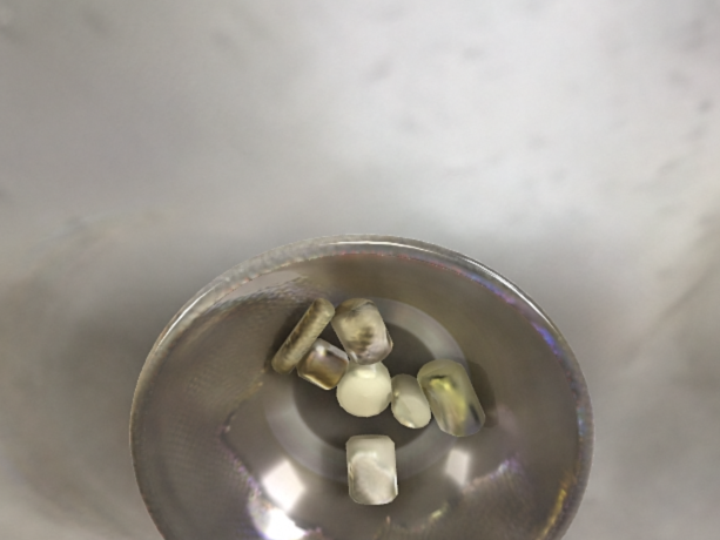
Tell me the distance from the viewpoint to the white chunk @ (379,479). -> About 198 mm.
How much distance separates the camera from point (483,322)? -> About 175 mm.
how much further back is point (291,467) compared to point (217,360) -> About 30 mm.
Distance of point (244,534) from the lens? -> About 192 mm.
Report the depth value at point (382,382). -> About 189 mm.
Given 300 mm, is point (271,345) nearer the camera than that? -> Yes.
